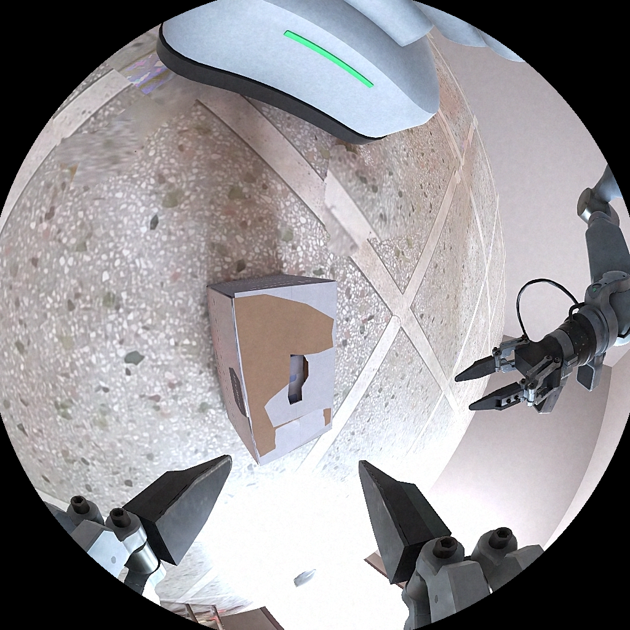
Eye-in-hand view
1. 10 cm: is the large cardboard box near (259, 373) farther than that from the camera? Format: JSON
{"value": true}
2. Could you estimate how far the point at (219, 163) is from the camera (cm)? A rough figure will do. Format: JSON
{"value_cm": 32}
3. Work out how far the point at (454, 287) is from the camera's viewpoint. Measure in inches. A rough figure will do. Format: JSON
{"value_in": 41}
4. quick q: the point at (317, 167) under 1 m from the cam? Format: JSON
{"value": true}
